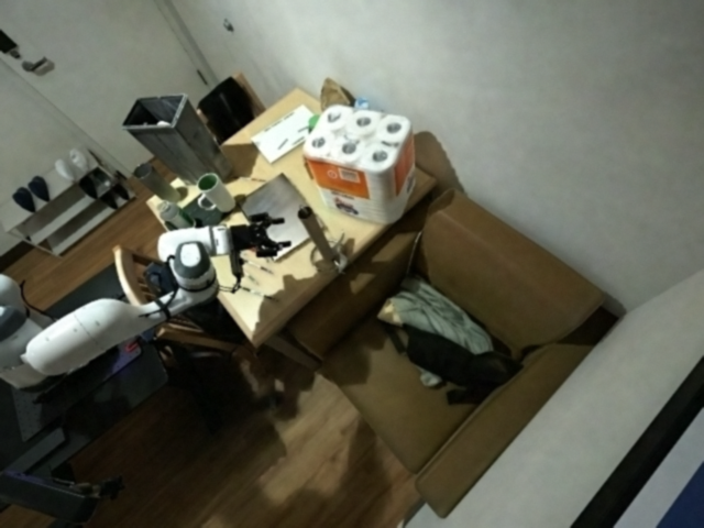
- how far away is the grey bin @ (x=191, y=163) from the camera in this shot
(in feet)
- About 4.5 ft.
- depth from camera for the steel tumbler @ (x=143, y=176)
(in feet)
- About 4.6 ft.
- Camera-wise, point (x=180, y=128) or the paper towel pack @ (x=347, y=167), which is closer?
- The paper towel pack @ (x=347, y=167).
